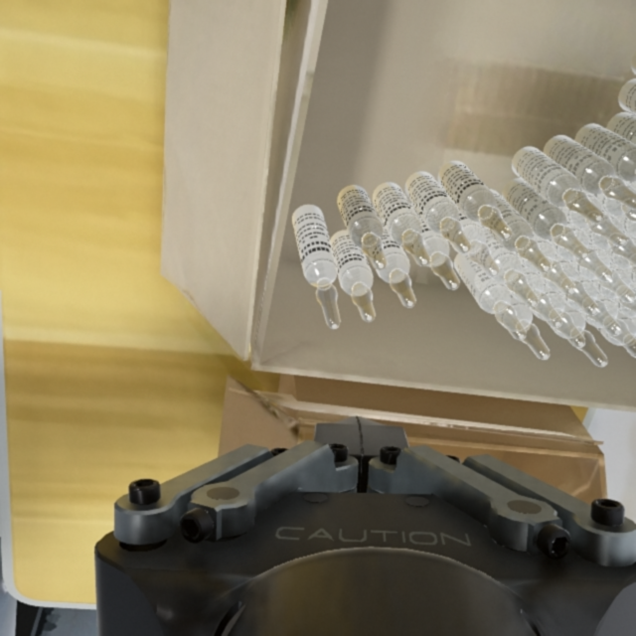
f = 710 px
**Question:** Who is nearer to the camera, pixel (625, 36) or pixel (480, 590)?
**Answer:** pixel (480, 590)

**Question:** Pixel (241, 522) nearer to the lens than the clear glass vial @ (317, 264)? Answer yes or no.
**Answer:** yes

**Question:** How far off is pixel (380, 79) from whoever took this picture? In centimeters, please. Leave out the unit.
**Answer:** 37.3

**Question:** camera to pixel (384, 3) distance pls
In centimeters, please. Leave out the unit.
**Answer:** 35.6

